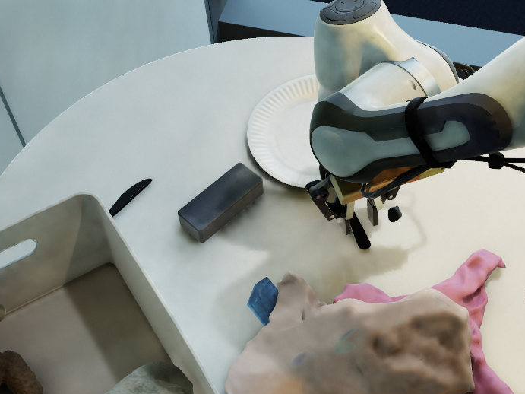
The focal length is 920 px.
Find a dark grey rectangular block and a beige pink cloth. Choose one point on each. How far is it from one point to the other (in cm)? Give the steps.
Dark grey rectangular block: pixel (223, 210), depth ≈ 129.9 cm
Beige pink cloth: pixel (417, 332), depth ≈ 111.6 cm
Gap in the image plane ≈ 29.7 cm
Depth gap = 129.9 − 111.6 = 18.3 cm
Distance = √(gap in the image plane² + depth gap²) = √(29.7² + 18.3²) = 34.9 cm
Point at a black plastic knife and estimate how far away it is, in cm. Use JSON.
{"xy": [138, 185], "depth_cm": 136.5}
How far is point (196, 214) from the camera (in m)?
1.298
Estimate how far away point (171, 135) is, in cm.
141.5
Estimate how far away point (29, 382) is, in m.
1.175
